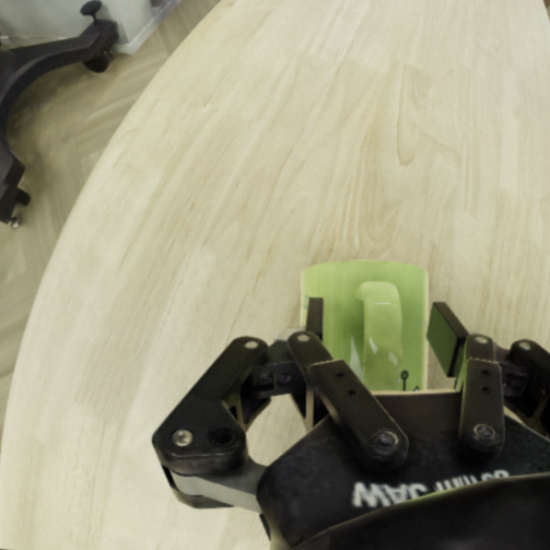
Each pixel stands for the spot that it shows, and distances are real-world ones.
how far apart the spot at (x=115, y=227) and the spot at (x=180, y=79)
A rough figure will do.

The spot at (x=115, y=227) and the spot at (x=180, y=79) are 6 inches apart.

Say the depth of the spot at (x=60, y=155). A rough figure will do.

Relative to the camera, the spot at (x=60, y=155) sits at a depth of 39 inches.

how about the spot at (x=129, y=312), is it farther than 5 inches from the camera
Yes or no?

yes

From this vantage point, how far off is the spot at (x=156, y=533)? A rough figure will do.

The depth of the spot at (x=156, y=533) is 9 inches.

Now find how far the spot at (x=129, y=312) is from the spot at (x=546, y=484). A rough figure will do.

The spot at (x=546, y=484) and the spot at (x=129, y=312) are 11 inches apart.

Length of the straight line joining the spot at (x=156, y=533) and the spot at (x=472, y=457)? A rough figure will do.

The actual distance between the spot at (x=156, y=533) and the spot at (x=472, y=457) is close to 11 inches.

